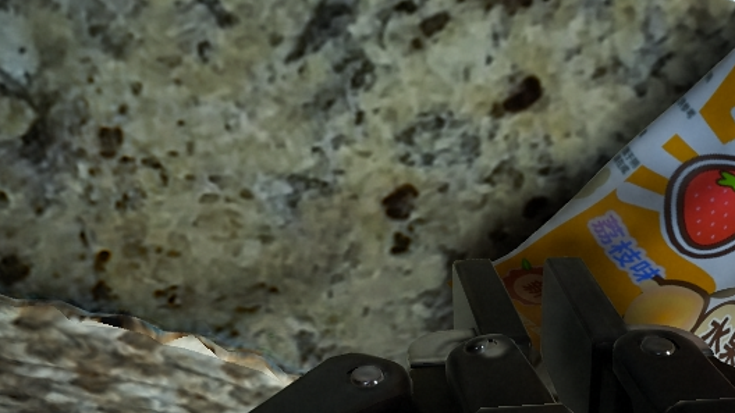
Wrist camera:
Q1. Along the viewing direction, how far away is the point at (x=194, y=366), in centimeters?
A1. 21.3 cm

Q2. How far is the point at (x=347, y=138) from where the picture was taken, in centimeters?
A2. 18.3 cm

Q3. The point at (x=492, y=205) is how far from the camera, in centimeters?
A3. 19.4 cm

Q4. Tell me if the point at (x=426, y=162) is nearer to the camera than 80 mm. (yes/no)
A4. no

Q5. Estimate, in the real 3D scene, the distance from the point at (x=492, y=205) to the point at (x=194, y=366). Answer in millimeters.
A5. 83 mm

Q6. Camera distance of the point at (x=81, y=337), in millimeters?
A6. 206 mm

